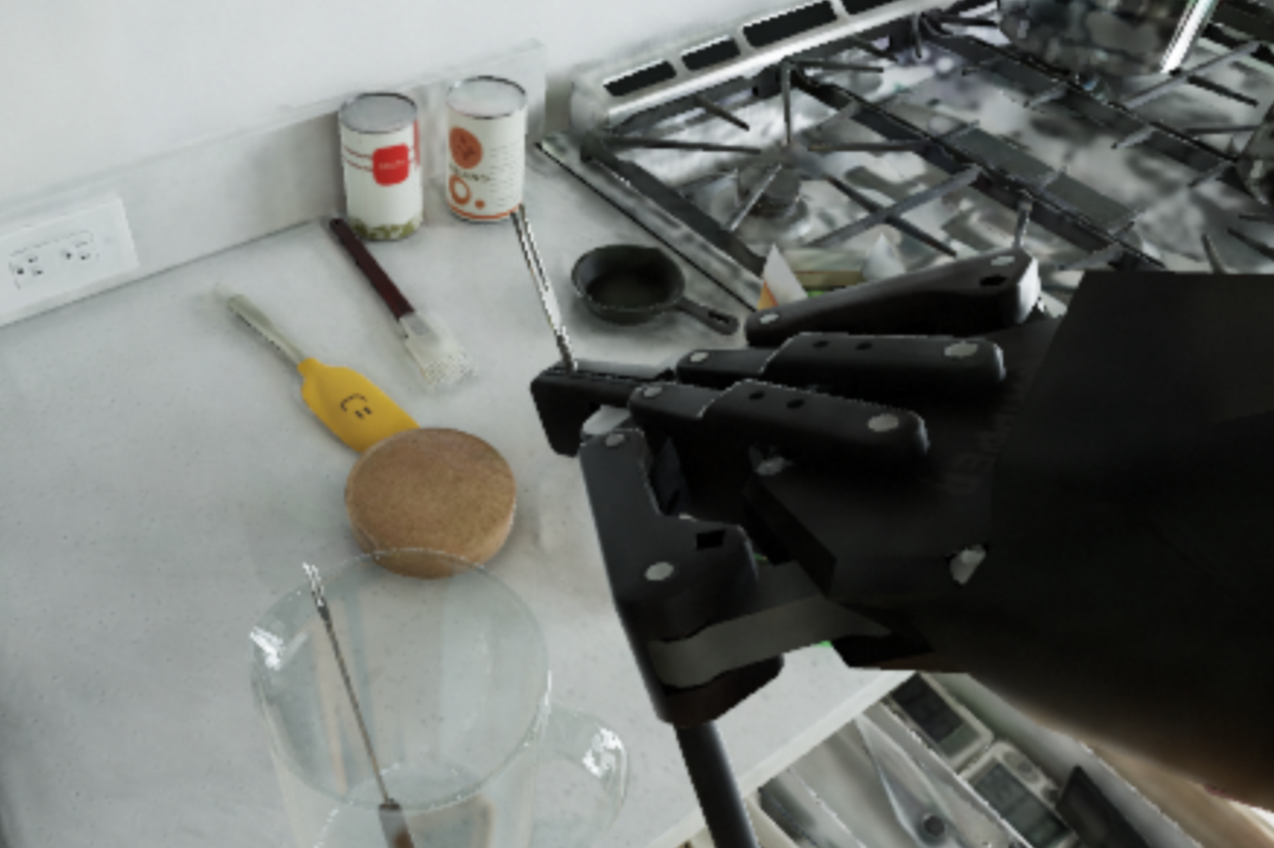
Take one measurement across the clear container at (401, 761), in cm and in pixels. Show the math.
True size ≈ 13.1 cm
Opposite edges: (295, 837), (549, 658)
Size in the image = √((549 − 295)² + (837 − 658)²) = 311 px
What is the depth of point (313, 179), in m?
0.953
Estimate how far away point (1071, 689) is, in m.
0.140
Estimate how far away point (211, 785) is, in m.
0.588
